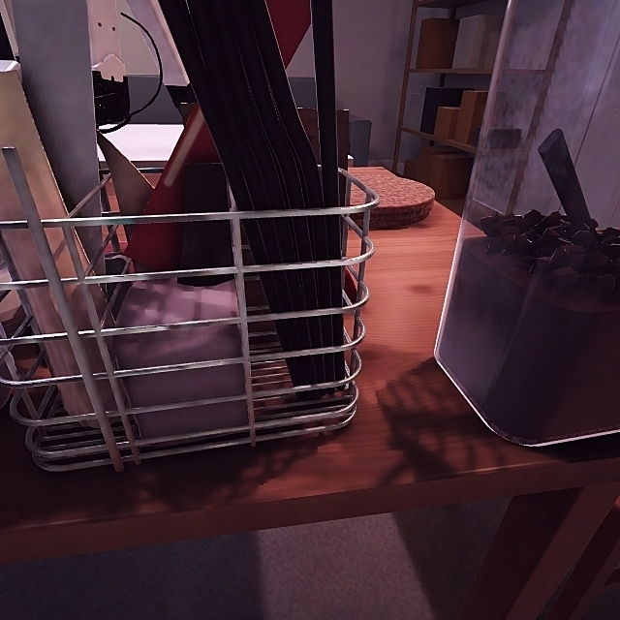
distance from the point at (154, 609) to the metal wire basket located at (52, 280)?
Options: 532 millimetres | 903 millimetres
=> 903 millimetres
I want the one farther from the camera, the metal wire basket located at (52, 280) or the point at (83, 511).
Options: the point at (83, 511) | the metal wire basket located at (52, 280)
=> the point at (83, 511)
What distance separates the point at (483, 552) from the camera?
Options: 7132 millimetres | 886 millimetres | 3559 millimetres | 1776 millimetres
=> 886 millimetres
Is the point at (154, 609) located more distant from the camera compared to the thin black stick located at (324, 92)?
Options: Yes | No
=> Yes
